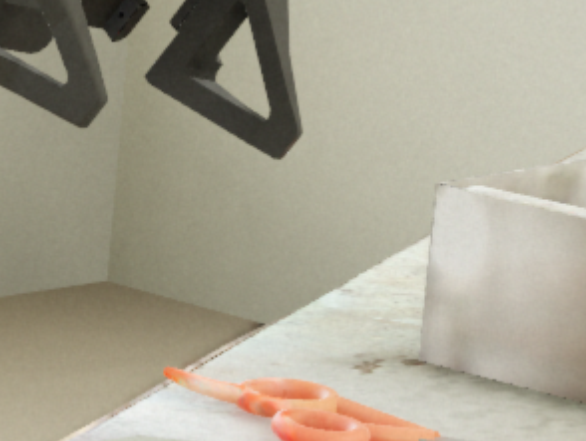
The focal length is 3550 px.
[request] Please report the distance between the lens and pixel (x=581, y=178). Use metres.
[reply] About 1.46 m
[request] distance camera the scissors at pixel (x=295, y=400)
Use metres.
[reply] About 1.27 m
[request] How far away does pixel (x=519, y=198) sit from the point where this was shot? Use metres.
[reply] About 1.36 m
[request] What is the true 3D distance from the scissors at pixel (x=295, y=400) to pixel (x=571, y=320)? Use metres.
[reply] About 0.13 m
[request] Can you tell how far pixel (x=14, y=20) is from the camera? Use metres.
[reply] About 1.26 m
